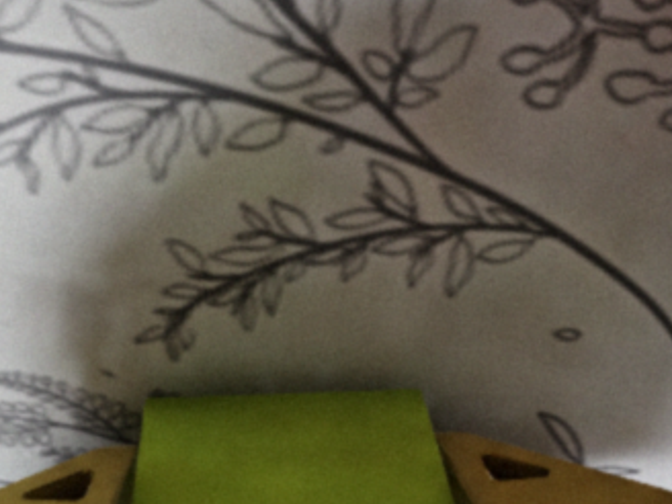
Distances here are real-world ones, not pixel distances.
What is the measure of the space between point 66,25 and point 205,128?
0.049 feet

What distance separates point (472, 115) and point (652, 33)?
0.017 metres

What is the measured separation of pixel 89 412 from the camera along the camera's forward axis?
9.3 cm

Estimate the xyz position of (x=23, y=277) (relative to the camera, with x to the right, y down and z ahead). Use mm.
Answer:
(-32, 3, 82)

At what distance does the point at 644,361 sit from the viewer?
0.320 feet

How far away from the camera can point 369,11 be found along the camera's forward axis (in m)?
0.072

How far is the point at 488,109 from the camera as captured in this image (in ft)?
0.256

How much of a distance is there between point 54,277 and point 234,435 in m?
0.025

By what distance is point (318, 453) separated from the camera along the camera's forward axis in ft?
0.279

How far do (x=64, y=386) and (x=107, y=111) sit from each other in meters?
0.034

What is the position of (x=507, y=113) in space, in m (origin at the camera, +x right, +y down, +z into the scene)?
(0.016, -0.013, 0.079)

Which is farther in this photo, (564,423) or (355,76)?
(564,423)

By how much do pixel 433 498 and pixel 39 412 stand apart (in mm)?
46

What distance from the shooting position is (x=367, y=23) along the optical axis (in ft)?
0.238

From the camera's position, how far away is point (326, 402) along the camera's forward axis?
92 mm

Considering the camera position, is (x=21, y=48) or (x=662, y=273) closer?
(x=21, y=48)

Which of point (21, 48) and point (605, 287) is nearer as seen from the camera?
point (21, 48)

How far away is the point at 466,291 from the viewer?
0.089m

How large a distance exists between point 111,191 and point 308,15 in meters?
0.025

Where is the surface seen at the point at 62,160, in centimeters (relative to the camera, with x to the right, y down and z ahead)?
(-2.6, -0.9, 7.6)

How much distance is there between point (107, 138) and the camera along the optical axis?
7.5 cm
